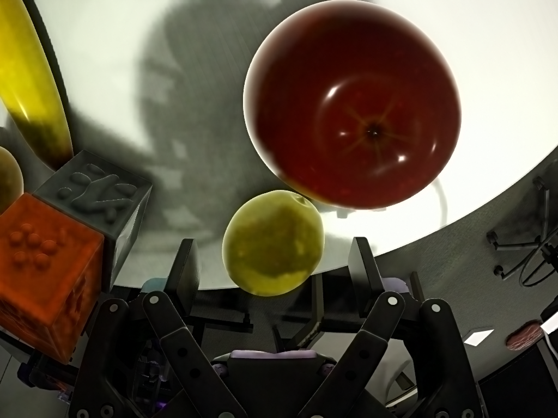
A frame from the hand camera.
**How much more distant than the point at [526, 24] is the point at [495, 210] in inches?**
39.5

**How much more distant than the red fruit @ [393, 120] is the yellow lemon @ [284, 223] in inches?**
2.3

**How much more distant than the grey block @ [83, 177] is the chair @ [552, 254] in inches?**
31.5

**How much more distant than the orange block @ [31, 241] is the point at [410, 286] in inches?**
52.1

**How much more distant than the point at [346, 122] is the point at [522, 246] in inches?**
39.0

